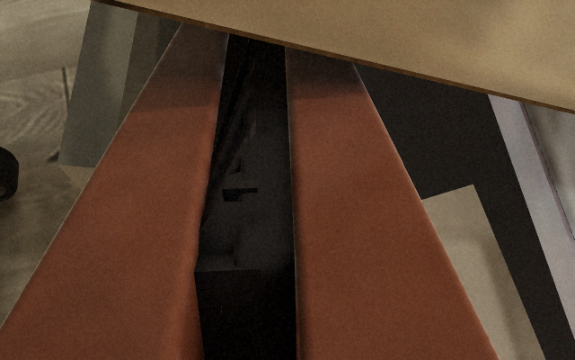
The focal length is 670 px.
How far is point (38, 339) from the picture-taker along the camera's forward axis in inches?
1.06

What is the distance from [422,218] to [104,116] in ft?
0.61

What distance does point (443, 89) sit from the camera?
59.4 centimetres

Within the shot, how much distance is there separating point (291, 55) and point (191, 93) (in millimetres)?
10

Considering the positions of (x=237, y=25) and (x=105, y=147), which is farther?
(x=105, y=147)

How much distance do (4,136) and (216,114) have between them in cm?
110.2

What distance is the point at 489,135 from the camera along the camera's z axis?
580 mm

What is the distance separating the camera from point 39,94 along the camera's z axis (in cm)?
107.8

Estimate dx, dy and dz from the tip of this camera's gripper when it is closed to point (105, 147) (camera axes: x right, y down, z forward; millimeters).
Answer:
(-52, -6, 134)

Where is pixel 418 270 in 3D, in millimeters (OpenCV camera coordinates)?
(6, 4, 30)

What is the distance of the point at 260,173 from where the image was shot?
3.9 cm

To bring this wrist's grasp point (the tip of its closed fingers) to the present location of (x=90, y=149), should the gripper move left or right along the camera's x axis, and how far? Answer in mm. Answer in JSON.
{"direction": "left", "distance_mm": 57}

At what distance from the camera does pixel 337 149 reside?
0.04 meters

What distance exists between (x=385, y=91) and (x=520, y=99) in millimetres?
552

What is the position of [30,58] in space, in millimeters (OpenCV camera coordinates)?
(-417, -197, 1097)

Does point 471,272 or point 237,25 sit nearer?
point 237,25

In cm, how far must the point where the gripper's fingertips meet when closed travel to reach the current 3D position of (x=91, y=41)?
16.3

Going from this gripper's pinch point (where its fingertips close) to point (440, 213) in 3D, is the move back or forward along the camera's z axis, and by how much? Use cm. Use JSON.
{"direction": "forward", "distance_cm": 12.5}

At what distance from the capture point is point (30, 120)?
41.88 inches

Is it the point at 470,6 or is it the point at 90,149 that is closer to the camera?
the point at 470,6

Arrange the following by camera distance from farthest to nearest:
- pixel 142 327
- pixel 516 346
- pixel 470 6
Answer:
pixel 516 346 → pixel 470 6 → pixel 142 327

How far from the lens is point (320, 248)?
32 mm

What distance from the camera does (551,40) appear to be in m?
0.06

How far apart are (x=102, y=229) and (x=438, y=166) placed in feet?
1.82

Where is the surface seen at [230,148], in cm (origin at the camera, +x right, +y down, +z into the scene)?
(-0.4, -0.2, 4.3)

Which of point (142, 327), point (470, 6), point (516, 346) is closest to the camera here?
point (142, 327)

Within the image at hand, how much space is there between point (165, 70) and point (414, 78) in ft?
1.86
